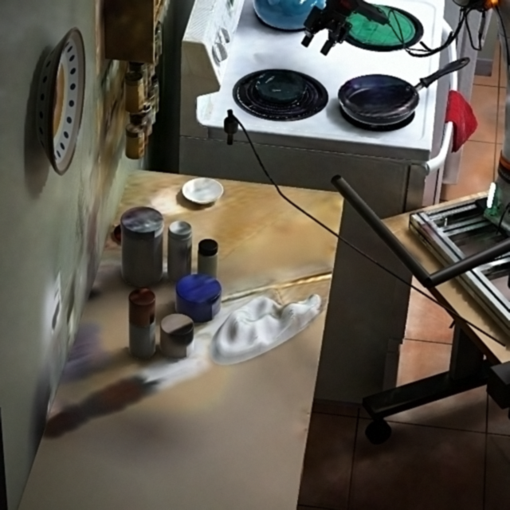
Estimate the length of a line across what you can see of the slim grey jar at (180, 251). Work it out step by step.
Real span ≈ 5.4 cm
Opposite edges: (167, 251), (192, 251)
Apparent span = 192 − 167 = 25 px
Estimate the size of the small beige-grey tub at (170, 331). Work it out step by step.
Real span ≈ 9.4 cm
Opposite edges: (177, 313), (177, 358)
Apparent span = 358 − 313 = 45 px
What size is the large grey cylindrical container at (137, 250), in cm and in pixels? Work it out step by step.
Real span ≈ 17.9 cm
Opposite edges: (142, 206), (142, 286)
Apparent span = 286 − 206 = 80 px
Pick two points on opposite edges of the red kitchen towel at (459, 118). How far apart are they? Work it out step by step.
Real span ≈ 14.0 cm
Opposite edges: (454, 91), (465, 142)
Apparent span = √((465 − 454)² + (142 − 91)²) = 52 px
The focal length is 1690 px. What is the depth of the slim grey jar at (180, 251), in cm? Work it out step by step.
Distance from the camera = focal length × real span ÷ apparent span = 1690 × 5.4 ÷ 25 = 365.0 cm
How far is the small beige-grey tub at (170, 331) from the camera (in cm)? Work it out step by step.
Distance from the camera = focal length × real span ÷ apparent span = 1690 × 9.4 ÷ 45 = 353.0 cm
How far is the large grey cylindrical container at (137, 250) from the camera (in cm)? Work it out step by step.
Distance from the camera = focal length × real span ÷ apparent span = 1690 × 17.9 ÷ 80 = 378.1 cm
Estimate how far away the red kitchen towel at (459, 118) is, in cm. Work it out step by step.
Distance from the camera = focal length × real span ÷ apparent span = 1690 × 14.0 ÷ 52 = 455.0 cm
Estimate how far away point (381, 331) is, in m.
4.60
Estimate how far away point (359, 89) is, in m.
4.39
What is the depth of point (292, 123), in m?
4.29
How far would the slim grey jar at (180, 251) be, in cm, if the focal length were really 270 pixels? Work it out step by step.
Distance from the camera = focal length × real span ÷ apparent span = 270 × 5.4 ÷ 25 = 58.3 cm
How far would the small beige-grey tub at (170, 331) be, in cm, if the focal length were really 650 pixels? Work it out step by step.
Distance from the camera = focal length × real span ÷ apparent span = 650 × 9.4 ÷ 45 = 135.8 cm
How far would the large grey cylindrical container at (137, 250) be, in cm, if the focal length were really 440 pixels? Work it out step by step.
Distance from the camera = focal length × real span ÷ apparent span = 440 × 17.9 ÷ 80 = 98.4 cm
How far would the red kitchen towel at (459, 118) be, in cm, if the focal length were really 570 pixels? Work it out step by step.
Distance from the camera = focal length × real span ÷ apparent span = 570 × 14.0 ÷ 52 = 153.5 cm
